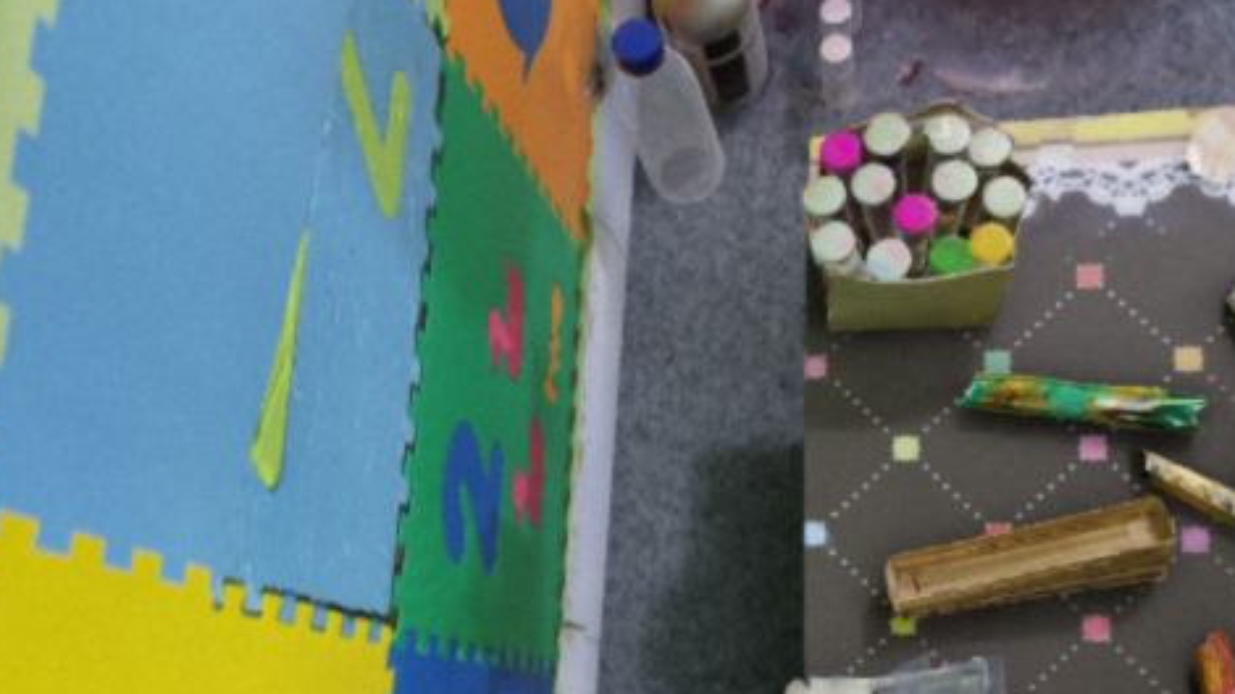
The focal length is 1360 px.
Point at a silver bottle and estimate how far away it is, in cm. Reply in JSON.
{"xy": [721, 32], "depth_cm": 96.7}
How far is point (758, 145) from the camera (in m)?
1.080
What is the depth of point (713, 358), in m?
1.056
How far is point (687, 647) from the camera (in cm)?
101.9
